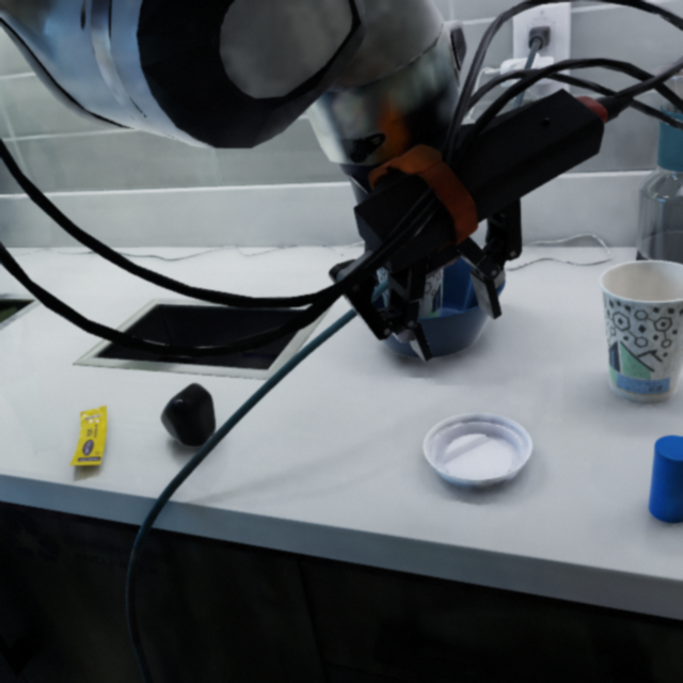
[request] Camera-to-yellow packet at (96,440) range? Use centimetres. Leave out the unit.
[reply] 70.2
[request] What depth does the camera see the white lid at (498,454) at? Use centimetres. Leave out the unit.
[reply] 60.8
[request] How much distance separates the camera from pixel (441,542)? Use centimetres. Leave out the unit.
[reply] 53.0
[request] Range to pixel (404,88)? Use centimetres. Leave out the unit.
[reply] 35.6
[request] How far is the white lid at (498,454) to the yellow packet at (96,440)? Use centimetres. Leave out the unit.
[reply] 40.2
